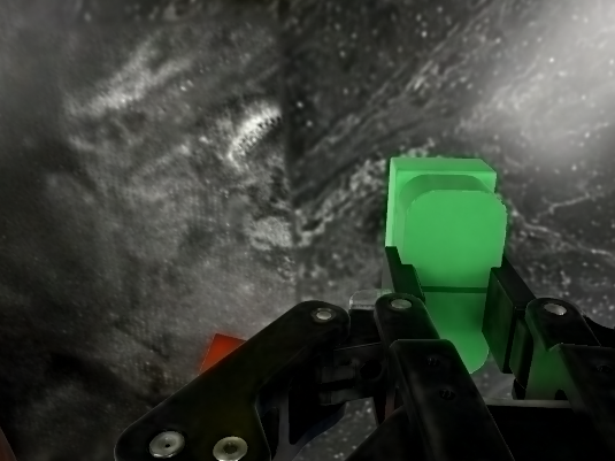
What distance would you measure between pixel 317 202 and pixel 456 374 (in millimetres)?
135

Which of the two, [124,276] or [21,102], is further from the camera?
[124,276]

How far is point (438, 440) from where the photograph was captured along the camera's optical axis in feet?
0.249

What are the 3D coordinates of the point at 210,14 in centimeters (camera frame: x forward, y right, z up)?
(19.6, -3.6, 8.0)

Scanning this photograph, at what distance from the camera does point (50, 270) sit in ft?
0.779

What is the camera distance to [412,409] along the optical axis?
86 millimetres

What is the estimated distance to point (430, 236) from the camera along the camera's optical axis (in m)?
0.148

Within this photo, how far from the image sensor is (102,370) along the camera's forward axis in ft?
0.837

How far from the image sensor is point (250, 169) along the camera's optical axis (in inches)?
8.49

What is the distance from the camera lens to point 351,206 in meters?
0.219

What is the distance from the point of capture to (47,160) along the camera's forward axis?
219mm

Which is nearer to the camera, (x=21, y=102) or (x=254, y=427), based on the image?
(x=254, y=427)

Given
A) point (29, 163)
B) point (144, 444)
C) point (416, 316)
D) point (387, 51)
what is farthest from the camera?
point (29, 163)

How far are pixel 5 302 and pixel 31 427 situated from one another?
0.071 m

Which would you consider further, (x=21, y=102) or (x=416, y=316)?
(x=21, y=102)

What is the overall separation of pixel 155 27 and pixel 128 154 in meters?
0.052

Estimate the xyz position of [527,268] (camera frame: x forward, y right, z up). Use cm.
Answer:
(22.4, 9.5, -1.6)

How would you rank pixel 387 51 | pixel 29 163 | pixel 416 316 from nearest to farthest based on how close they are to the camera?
pixel 416 316
pixel 387 51
pixel 29 163

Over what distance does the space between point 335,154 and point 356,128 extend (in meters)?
0.014

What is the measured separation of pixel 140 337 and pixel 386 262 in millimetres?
142

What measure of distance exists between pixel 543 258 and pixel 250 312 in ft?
0.428

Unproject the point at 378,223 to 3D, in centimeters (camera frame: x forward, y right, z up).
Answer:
(22.1, 3.0, 0.3)

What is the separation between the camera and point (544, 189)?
212 millimetres
